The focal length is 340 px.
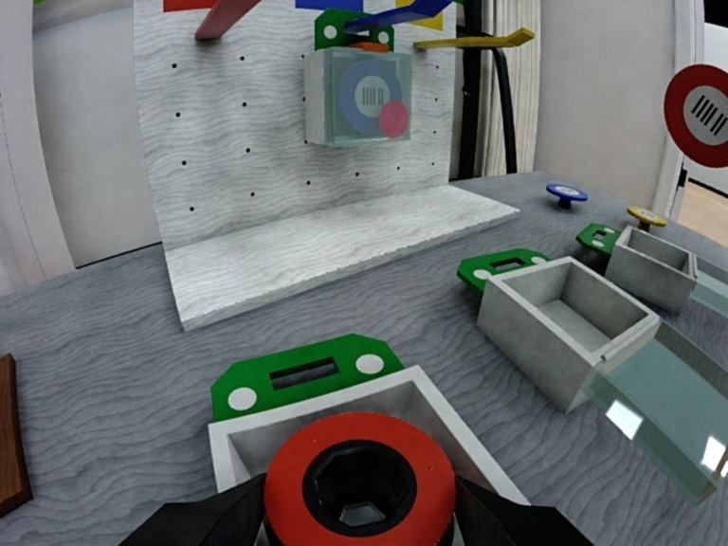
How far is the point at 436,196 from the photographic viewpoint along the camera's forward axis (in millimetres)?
378

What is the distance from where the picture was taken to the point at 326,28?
21.1 centimetres

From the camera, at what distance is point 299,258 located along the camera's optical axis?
244 millimetres

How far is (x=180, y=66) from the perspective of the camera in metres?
0.199

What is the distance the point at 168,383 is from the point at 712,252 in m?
0.611

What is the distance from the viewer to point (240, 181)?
0.272 metres

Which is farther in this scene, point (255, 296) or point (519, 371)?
point (255, 296)

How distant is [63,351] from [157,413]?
104 millimetres

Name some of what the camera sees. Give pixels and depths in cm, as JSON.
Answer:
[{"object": "blue cap", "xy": [573, 195], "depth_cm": 36.5}, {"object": "box", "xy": [619, 345], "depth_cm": 11.7}, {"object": "yellow cap", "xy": [655, 219], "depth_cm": 31.2}]

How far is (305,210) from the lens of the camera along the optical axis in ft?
1.060

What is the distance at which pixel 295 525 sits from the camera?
6.3 centimetres

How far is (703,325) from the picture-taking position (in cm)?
17.0

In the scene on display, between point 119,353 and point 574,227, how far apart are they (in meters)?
0.436

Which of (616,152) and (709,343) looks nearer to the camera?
(709,343)

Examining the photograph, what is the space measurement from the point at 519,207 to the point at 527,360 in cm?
28.9

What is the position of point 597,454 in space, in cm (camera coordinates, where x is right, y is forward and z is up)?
(10.1, 10.7, -7.8)

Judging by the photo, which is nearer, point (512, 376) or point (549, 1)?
point (512, 376)

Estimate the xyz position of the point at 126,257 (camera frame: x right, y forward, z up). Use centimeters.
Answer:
(-22.7, 26.9, 1.5)
